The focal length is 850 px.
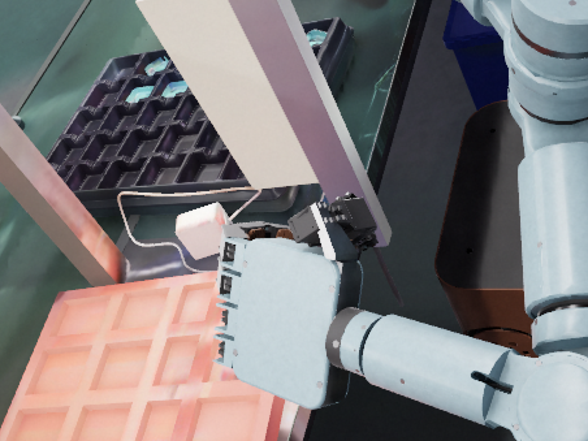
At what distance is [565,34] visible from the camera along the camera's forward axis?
49.8 centimetres

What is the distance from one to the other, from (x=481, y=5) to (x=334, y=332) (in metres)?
0.24

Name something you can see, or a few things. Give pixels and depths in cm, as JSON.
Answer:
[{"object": "white charger", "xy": [200, 237], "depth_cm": 99.4}]

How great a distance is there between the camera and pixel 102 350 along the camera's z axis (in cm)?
95.0

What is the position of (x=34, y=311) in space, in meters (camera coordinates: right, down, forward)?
(-0.332, 0.117, 1.088)

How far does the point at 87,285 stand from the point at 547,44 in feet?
2.38

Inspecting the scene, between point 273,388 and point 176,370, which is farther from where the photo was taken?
point 176,370

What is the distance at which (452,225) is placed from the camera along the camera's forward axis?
5.032ft

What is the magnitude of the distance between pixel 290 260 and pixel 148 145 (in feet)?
2.10

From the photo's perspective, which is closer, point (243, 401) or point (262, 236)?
point (262, 236)

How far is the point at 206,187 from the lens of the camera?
1.04 meters

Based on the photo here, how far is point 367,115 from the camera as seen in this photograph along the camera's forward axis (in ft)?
3.53

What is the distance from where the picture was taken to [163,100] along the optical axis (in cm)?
122.2

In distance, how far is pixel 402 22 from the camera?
1180 millimetres

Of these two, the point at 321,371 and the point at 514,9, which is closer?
the point at 514,9

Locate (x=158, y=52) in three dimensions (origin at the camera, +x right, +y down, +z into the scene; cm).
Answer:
(-20.9, -25.7, 131.9)

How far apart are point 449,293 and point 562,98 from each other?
94.8 cm

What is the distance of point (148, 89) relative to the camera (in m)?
1.28
